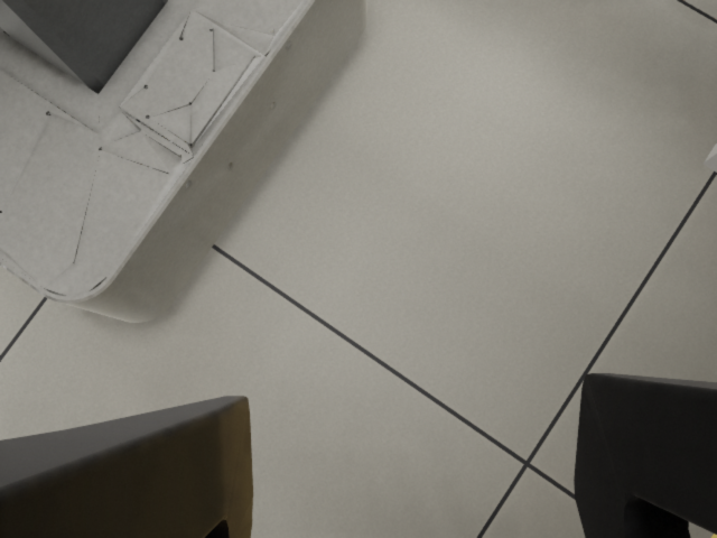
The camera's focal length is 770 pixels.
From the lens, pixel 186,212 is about 0.78 m away.
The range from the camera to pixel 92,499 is 0.04 m.
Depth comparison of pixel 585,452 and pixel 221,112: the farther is pixel 221,112.
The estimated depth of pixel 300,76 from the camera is 0.84 m.
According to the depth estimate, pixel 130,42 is 0.75 m from the camera.
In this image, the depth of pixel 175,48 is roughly 0.75 m.
